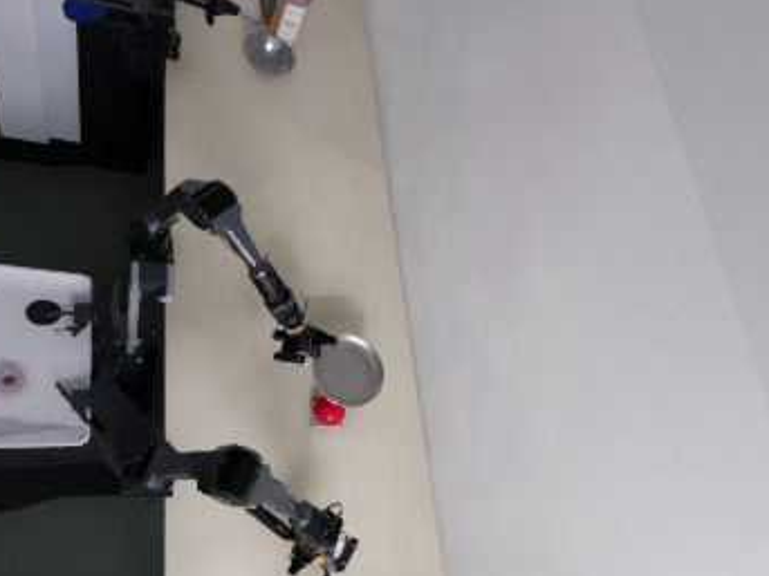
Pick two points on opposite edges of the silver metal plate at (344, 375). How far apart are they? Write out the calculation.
Actual size ≈ 20.0 cm
Opposite edges: (347, 333), (347, 407)
Size in pixels = 407 - 333 = 74 px
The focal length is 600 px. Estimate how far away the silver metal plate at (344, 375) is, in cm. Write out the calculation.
Distance = focal length × actual size / size in pixels = 600 × 20.0 / 74 = 162.2 cm
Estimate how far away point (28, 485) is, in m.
1.872
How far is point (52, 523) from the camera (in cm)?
192.4
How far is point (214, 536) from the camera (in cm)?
141.3
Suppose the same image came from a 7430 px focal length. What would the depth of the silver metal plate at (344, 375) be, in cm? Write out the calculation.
Distance = focal length × actual size / size in pixels = 7430 × 20.0 / 74 = 2008.1 cm
